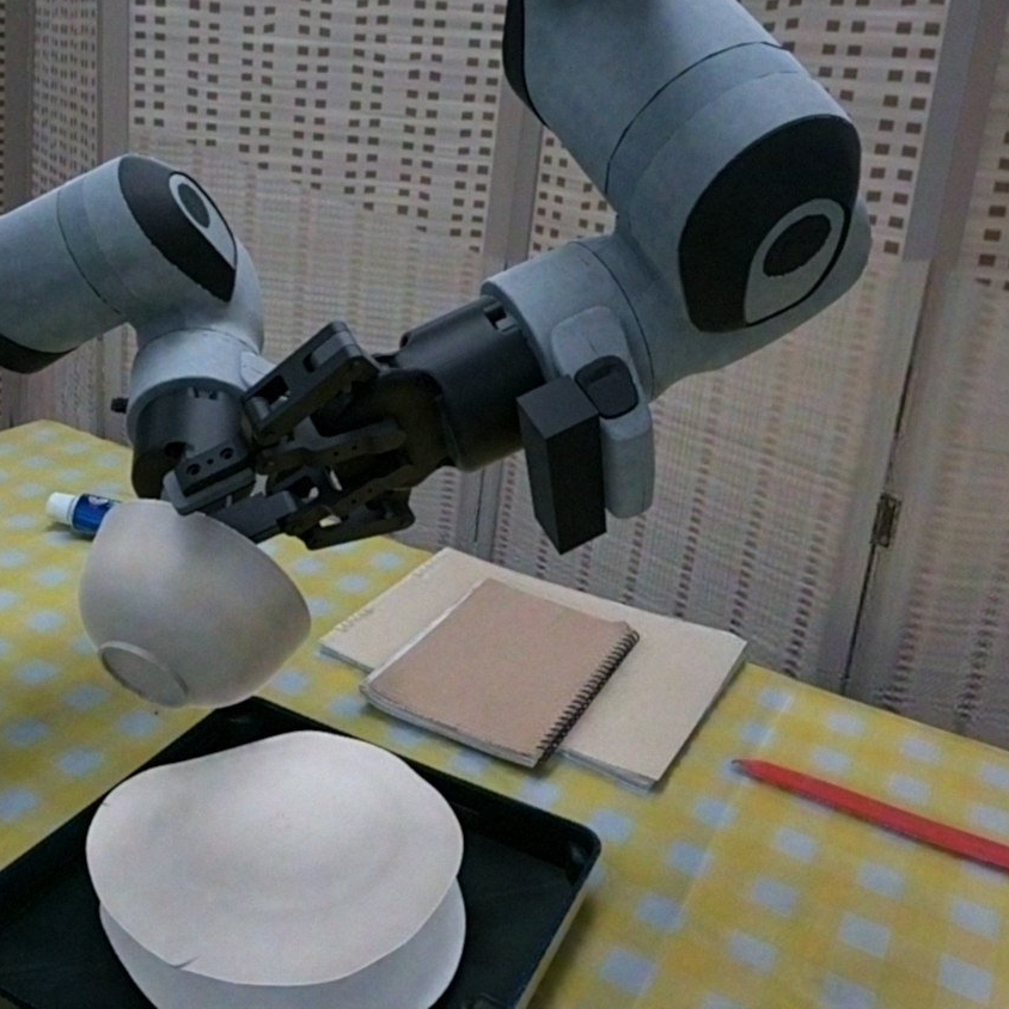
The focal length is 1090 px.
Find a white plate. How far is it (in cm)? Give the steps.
Position in the image: (179, 860)
Edge pixels: (106, 910), (456, 818)
Size in pixels = √((456 − 106)² + (910 − 818)²) = 362 px
True size ≈ 19.9 cm
Depth = focal length × true size ÷ size in pixels = 1090 × 19.9 ÷ 362 = 59.9 cm
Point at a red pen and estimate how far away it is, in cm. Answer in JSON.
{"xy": [961, 843], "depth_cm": 72.6}
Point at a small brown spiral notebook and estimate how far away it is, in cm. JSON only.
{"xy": [502, 672], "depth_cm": 86.9}
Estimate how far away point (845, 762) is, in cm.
82.0
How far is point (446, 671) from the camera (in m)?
0.865
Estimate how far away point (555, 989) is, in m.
0.604
